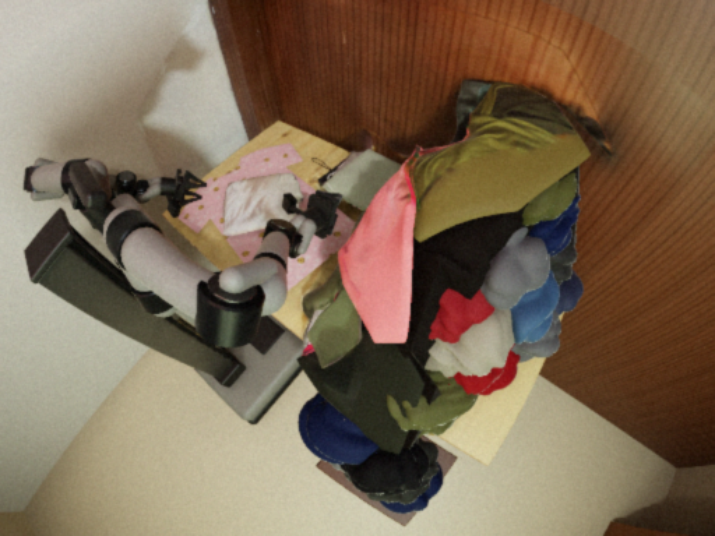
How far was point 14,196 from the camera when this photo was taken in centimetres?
54.9

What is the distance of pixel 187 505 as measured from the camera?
1.108 m

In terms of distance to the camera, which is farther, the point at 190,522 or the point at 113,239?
the point at 190,522

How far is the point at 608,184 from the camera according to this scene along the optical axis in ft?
1.913

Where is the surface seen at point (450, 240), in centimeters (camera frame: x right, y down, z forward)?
(17.1, -5.0, 56.1)

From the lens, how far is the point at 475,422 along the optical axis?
2.257 ft

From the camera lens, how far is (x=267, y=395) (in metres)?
1.240

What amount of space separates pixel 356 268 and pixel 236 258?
1.563 ft

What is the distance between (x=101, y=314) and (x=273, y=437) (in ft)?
3.511

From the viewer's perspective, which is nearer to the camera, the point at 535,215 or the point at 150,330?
the point at 535,215

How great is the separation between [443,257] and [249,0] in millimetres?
1050

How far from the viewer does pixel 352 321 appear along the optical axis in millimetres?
660

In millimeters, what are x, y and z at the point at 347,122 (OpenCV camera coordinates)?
(-37, -518, 1035)

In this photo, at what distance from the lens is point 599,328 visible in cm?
91.6

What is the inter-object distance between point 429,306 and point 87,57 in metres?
1.170

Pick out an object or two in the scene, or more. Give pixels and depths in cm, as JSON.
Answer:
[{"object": "olive garment", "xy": [503, 180], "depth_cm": 52.1}, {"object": "dark clothes", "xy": [324, 432], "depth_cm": 67.7}]

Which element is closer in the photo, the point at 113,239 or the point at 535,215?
the point at 113,239

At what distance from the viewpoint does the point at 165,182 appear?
0.773 m
